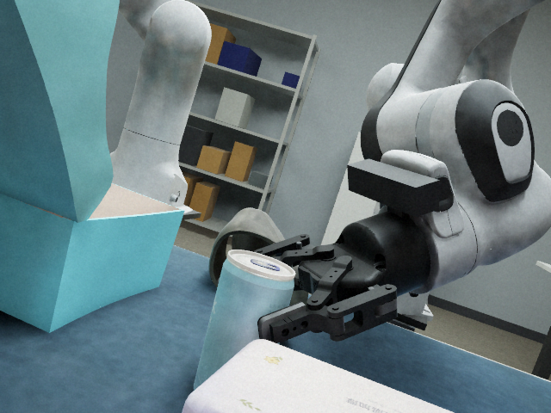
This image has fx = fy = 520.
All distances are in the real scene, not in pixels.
| spatial distance the spot at pixel (132, 136) to the spot at pixel (509, 109) | 68.3 cm |
| distance camera to the spot at pixel (132, 136) | 95.5 cm |
| spatial distance the spot at pixel (379, 158) to the spot at pixel (498, 98) | 13.8 cm |
| the spot at pixel (380, 356) camera distance | 63.0 cm |
| the spot at pixel (145, 392) ↔ the spot at pixel (161, 341) distance | 9.5 cm |
| the spot at pixel (509, 109) depth | 46.1 cm |
| the spot at pixel (498, 98) depth estimate | 45.9 cm |
| lens-to-spot at pixel (161, 341) distance | 48.6 cm |
